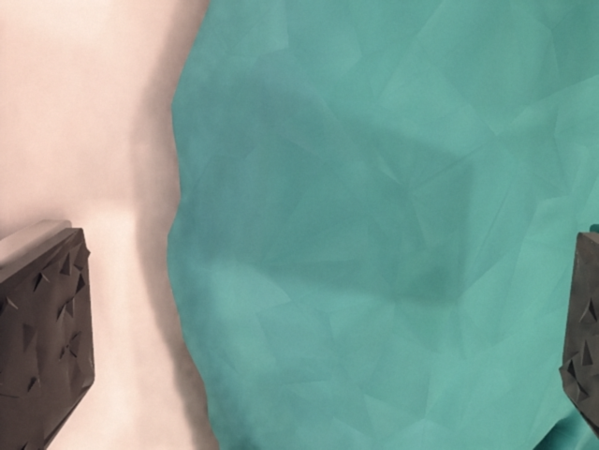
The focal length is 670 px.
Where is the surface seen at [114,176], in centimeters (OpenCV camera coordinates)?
(-2.6, -0.7, 9.6)

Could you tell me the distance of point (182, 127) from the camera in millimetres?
88

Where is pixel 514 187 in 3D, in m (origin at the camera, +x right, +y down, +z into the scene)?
(0.035, -0.006, 0.110)

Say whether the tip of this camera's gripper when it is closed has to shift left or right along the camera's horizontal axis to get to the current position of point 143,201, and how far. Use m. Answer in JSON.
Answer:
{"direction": "left", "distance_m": 0.027}

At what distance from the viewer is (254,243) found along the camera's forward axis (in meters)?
0.09

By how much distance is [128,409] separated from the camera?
0.12m

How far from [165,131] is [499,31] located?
5.2 centimetres

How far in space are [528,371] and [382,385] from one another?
1.25 inches

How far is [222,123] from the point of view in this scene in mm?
87

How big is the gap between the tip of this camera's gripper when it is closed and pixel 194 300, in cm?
1.9

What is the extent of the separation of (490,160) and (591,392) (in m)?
0.04

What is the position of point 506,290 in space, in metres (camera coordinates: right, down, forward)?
(0.035, 0.011, 0.114)

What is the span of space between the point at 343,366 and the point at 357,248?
19 millimetres

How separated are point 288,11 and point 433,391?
6.6 cm

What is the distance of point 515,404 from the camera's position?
0.12 m

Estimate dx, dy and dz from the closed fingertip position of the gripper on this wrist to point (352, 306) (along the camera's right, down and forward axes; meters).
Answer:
(0.004, 0.001, 0.011)

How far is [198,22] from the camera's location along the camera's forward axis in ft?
0.32

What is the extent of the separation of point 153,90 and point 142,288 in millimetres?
32

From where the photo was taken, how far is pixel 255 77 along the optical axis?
8.6 centimetres

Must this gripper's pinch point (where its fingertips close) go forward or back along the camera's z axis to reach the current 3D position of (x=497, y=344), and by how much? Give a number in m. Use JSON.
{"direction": "forward", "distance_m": 0.026}

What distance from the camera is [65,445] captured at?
108 millimetres

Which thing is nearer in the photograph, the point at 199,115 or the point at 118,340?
the point at 199,115

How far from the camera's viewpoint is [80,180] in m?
0.09

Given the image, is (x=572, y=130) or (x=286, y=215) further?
(x=572, y=130)

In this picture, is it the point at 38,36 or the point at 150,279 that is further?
the point at 150,279
